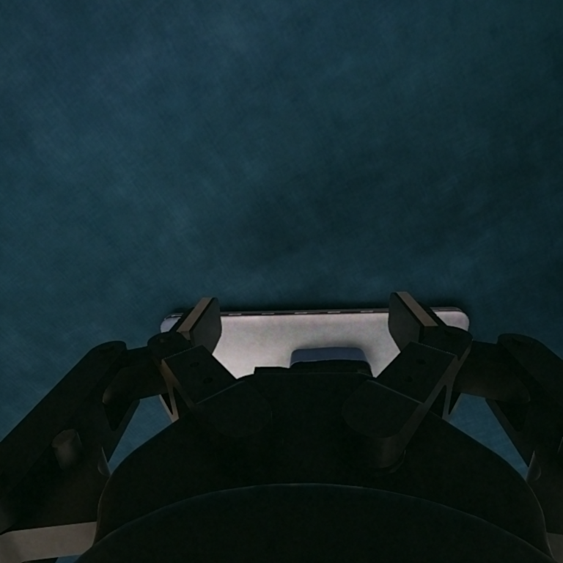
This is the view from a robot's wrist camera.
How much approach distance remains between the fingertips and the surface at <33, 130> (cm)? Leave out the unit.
4.4
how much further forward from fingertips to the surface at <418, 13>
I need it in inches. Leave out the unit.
1.7
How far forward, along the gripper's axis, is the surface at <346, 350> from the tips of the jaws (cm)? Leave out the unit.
3.3
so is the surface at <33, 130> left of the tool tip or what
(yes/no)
yes
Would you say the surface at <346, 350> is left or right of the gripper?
right
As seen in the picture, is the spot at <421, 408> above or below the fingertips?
below
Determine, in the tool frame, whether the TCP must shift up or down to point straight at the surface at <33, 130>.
up
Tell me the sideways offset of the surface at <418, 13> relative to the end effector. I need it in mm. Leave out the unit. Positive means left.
-54
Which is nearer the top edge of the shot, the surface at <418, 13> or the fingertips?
the surface at <418, 13>
